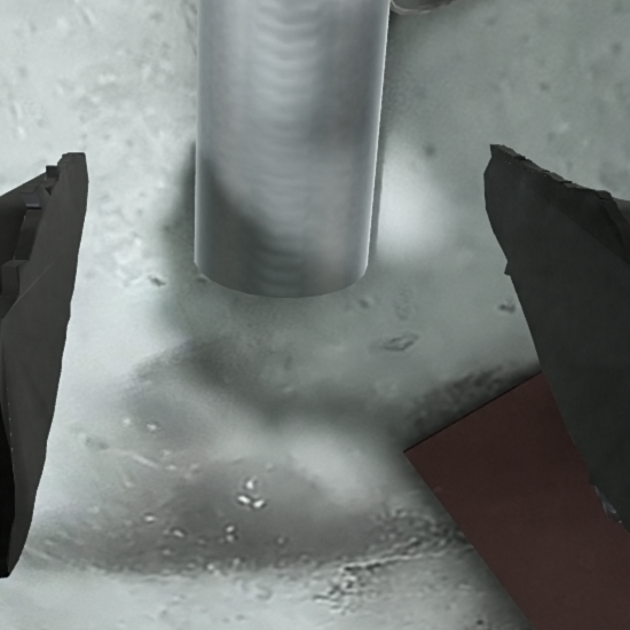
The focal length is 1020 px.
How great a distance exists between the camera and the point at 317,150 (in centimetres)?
15.7

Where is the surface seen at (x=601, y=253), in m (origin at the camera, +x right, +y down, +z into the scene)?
(0.026, -0.006, 0.095)

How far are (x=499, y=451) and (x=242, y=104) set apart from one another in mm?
103

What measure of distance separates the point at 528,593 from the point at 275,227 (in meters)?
0.121

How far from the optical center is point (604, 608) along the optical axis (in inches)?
9.61

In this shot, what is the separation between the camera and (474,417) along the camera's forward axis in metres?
0.217

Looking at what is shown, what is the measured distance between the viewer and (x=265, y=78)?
15.1 centimetres

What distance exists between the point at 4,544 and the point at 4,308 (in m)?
0.018

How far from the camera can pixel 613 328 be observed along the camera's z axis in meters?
0.094

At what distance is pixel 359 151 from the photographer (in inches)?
6.38

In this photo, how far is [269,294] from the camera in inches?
6.61

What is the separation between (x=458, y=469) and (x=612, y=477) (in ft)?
0.427

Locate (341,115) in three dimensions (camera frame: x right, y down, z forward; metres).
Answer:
(0.004, -0.031, 0.156)

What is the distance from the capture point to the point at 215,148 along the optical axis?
0.161 m

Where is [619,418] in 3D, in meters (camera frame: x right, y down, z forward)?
(0.026, 0.009, 0.092)

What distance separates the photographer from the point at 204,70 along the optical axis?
158mm

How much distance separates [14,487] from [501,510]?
167mm
